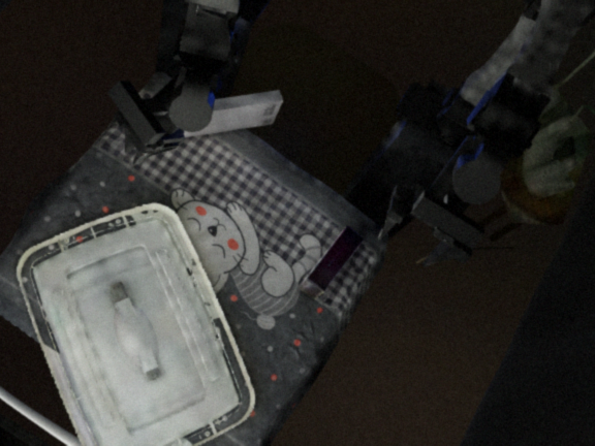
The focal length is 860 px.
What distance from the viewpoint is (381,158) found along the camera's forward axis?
1664 mm

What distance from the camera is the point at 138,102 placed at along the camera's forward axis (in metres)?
1.149

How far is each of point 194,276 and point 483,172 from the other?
54.4 cm

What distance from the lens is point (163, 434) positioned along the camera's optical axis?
1.312m

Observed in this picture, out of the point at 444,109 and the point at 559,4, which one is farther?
the point at 444,109

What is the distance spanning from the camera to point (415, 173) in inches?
64.80

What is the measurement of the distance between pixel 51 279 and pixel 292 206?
0.419 meters

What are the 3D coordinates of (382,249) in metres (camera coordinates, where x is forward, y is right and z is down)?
(1.519, 0.150, 0.046)

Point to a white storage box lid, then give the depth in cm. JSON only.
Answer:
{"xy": [133, 322], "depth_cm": 134.4}

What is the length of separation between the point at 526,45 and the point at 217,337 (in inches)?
25.41

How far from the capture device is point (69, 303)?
133.7cm

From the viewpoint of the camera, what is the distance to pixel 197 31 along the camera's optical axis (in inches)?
45.04

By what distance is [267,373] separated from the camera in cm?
138.0

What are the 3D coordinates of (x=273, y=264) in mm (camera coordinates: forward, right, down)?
(1436, -41, 70)

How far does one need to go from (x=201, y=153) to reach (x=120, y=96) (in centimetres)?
32.9

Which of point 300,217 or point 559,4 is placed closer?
point 559,4

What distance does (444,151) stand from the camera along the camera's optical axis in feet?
5.155

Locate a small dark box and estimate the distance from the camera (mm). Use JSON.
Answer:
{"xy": [349, 246], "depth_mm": 1406}
